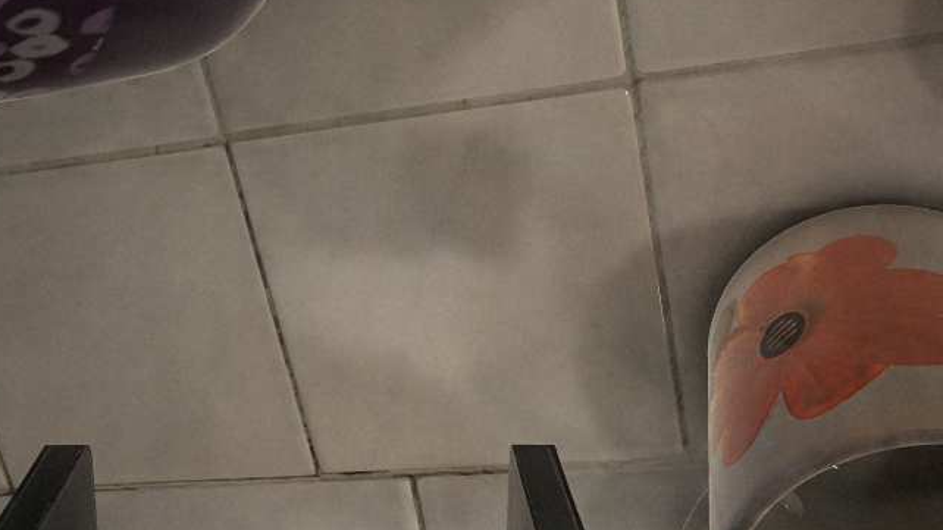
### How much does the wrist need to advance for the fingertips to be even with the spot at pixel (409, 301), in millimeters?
131 millimeters

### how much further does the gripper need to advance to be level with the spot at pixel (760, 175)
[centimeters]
10.1 centimeters

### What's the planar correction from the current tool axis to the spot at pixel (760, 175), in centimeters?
Right: 10.7 centimeters, up: 3.3 centimeters

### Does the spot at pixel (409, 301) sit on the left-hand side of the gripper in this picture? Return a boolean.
False

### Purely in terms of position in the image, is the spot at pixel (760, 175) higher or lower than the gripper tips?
Higher

